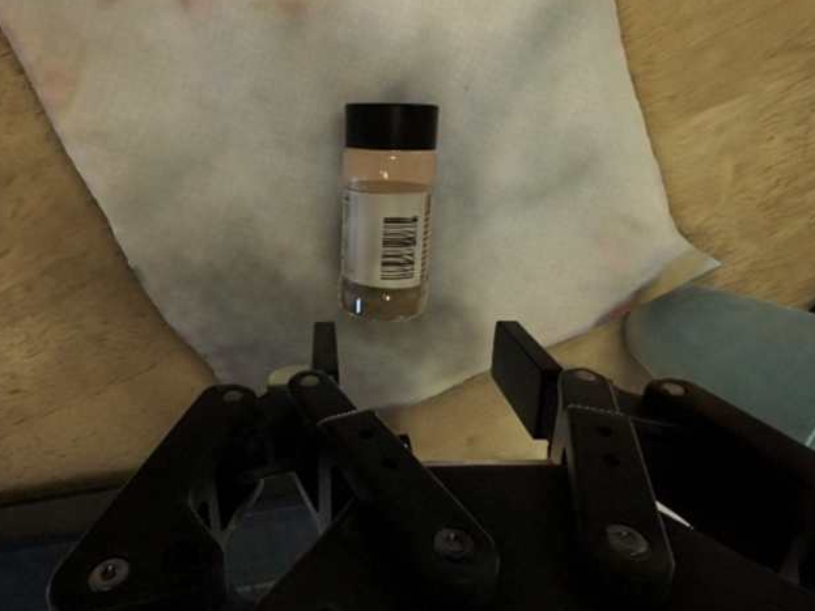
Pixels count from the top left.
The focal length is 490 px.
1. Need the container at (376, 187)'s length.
Around 8.0 centimeters long.
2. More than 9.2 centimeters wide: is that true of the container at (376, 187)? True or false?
false
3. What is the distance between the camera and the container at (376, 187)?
22.2 centimeters from the camera.
